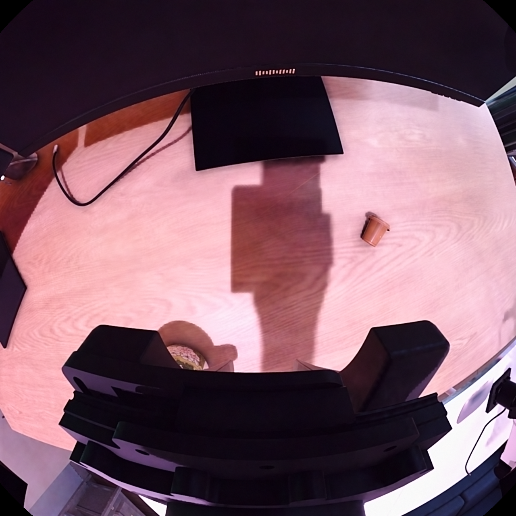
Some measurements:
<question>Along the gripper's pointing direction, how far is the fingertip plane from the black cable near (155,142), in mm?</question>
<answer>about 138 millimetres</answer>
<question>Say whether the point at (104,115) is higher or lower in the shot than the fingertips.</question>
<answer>higher</answer>
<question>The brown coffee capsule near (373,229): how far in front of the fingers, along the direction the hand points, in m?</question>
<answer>about 0.131 metres</answer>
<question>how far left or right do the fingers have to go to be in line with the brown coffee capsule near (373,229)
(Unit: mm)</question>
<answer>right 126 millimetres</answer>
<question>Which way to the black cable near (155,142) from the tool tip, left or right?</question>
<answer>left</answer>
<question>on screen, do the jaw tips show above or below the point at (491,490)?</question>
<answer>above</answer>
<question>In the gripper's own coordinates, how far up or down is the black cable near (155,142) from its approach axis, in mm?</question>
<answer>up 151 millimetres</answer>
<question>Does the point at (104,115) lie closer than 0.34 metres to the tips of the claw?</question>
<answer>yes</answer>
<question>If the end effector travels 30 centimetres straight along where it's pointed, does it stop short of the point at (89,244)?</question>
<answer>no</answer>
